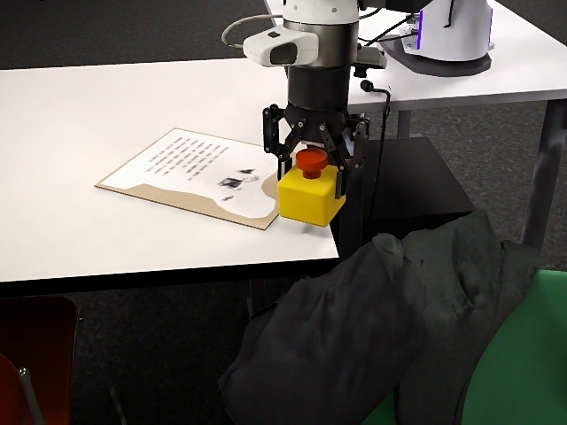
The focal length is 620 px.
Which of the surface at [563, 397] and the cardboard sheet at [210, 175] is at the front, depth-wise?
The surface at [563, 397]

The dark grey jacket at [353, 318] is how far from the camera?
67.3 cm

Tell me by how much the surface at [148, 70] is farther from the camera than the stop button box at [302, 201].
56.6 cm

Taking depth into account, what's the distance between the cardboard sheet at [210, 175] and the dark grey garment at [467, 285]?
42.9 cm

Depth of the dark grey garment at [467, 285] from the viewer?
71.8 cm

